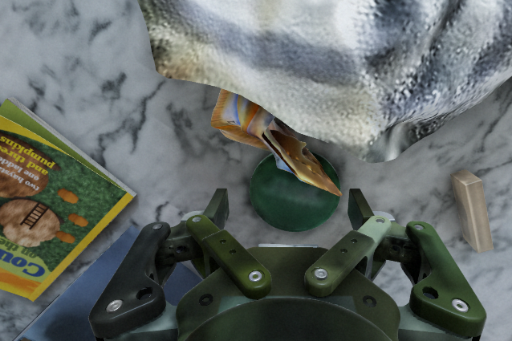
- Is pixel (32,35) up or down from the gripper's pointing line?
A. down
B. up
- B
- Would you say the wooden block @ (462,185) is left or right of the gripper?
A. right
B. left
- A
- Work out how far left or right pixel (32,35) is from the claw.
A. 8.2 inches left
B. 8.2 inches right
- A
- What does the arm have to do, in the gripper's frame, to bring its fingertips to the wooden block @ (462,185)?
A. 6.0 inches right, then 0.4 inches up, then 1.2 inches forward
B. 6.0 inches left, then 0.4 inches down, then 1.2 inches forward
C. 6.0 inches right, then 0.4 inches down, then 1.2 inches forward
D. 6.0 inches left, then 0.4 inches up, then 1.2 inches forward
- C
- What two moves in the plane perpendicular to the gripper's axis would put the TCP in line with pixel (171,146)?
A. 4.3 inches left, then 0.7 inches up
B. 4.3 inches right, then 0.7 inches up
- A
